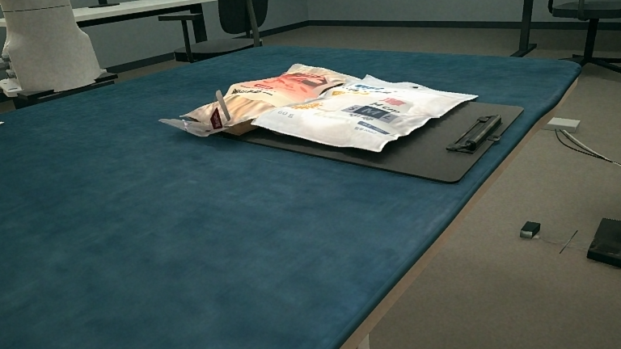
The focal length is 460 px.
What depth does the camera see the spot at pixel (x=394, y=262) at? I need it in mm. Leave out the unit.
296

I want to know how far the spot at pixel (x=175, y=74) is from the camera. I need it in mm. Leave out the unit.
894

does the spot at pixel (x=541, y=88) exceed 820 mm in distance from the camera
No

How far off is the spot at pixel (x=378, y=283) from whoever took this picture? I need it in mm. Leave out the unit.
278

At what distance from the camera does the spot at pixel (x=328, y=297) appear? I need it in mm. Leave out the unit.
270

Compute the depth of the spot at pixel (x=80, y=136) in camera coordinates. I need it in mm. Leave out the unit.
586

